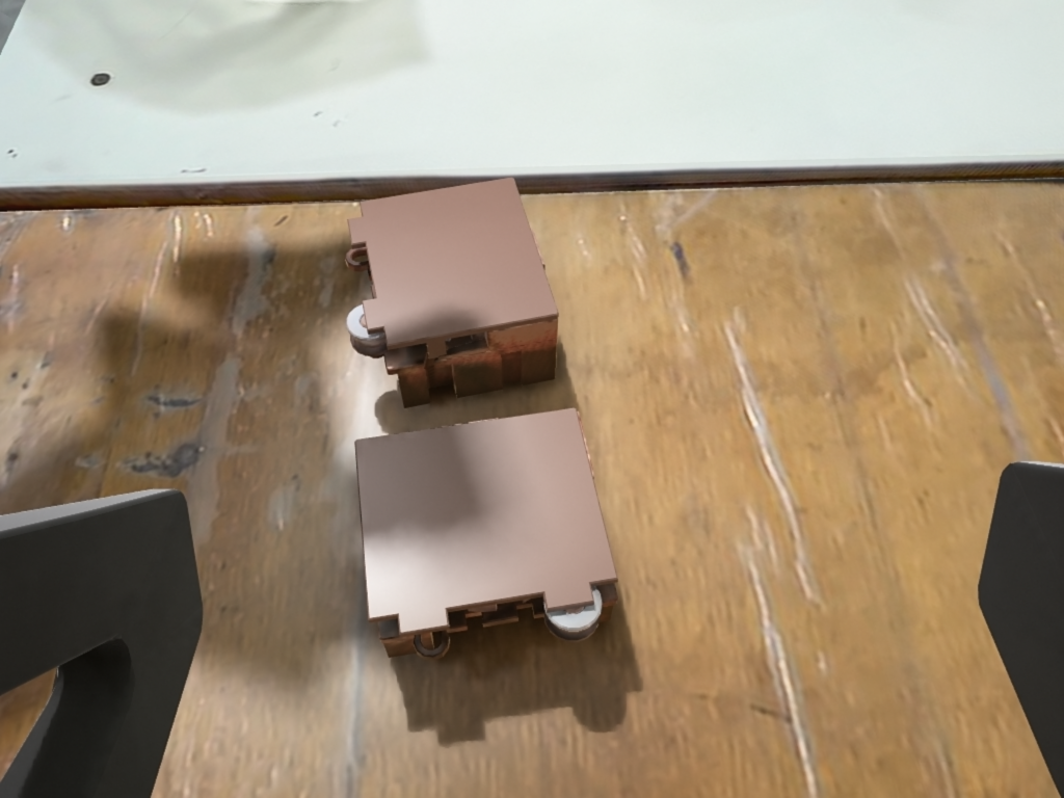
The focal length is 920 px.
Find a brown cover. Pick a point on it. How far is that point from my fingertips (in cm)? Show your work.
Where the fingertips would meet: pixel (587, 545), depth ~ 8.3 cm
Brown cover: pixel (421, 262), depth ~ 26.6 cm
Forward = object depth - fingertip depth = 26.6 - 8.3 = 18.3 cm
Right of the fingertips ~ -3.7 cm
Down from the fingertips ~ -5.3 cm
Straight-line distance = sqrt(forward**2 + right**2 + down**2) = sqrt(18.3**2 + (-3.7)**2 + (-5.3)**2) = 19.4 cm
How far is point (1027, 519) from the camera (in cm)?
7.6
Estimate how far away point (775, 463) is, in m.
0.27
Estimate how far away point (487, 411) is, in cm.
27.4
